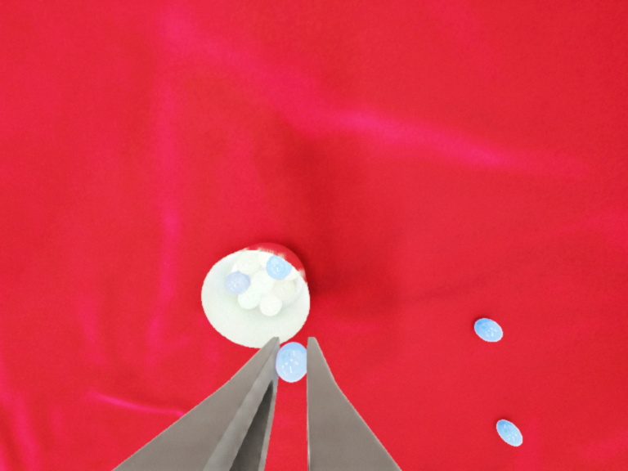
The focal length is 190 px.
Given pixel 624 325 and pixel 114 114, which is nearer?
pixel 114 114

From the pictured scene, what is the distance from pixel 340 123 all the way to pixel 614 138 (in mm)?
152

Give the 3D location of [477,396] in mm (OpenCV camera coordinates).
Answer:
(124, 122, 144)

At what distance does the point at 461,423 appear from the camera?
15.0cm

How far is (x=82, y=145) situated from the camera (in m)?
0.107

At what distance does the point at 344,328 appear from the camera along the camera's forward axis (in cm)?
13.2

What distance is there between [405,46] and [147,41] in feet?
0.426

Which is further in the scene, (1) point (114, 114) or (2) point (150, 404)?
(2) point (150, 404)

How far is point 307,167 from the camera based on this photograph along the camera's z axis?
0.109 meters

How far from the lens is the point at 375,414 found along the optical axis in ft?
0.489

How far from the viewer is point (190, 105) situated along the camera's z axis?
103 mm

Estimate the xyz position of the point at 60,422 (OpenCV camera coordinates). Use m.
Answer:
(-0.202, 0.149, 0.152)

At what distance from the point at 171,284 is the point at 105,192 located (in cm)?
6.6

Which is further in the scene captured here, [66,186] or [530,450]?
[530,450]

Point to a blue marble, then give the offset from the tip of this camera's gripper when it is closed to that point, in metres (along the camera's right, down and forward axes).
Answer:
(289, 362), offset (-0.001, -0.002, -0.013)

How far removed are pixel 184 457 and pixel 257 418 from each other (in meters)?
0.041

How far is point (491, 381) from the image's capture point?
0.141m

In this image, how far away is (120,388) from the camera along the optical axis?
0.470ft
